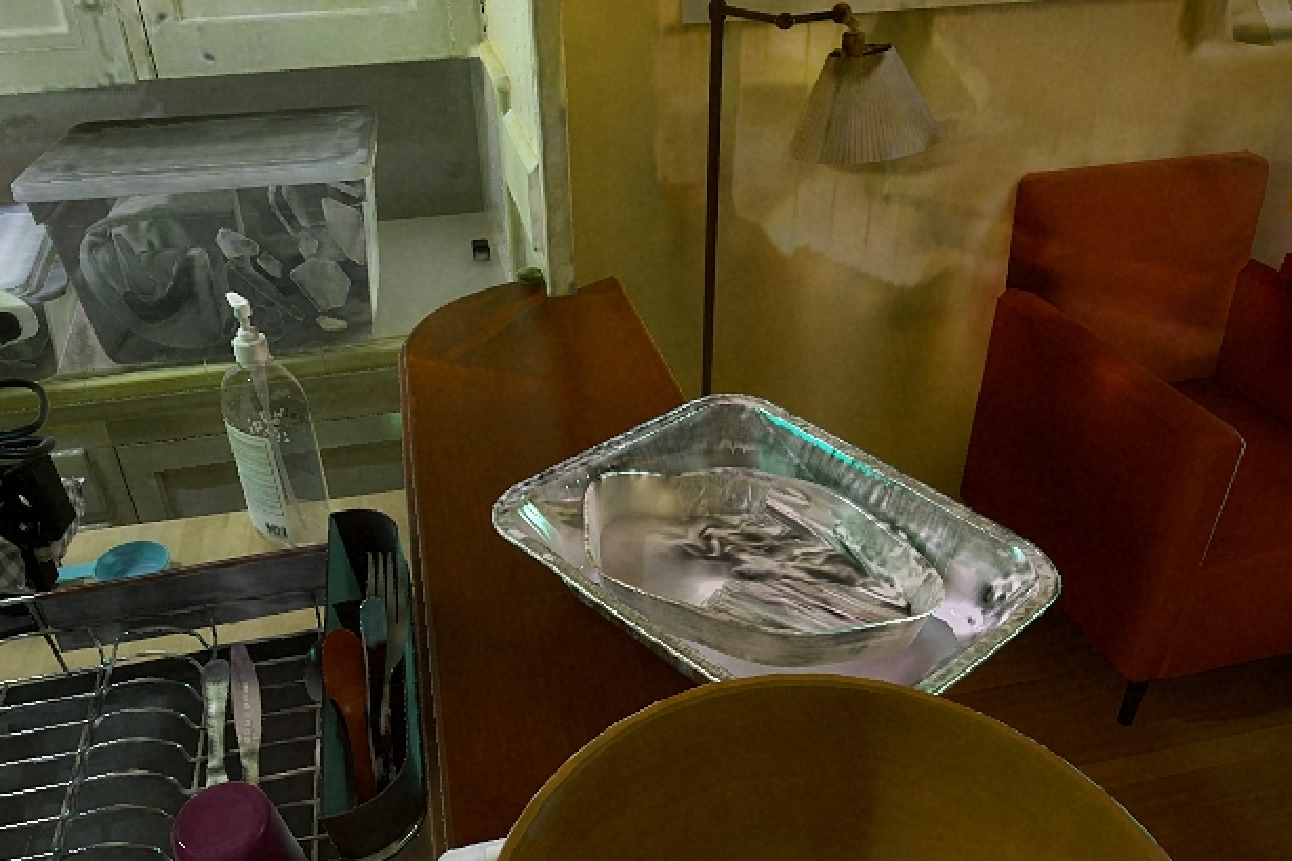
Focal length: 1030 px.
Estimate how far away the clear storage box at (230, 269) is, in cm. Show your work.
True span ≈ 39.3 cm
Opposite edges: (71, 285), (378, 255)
Apparent span = √((378 − 71)² + (285 − 255)²) = 308 px
Depth = focal length × true span / apparent span = 1030 × 39.3 / 308 = 131.4 cm
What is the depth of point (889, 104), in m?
1.721
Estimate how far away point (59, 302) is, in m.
1.438
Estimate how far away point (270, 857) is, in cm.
61.5
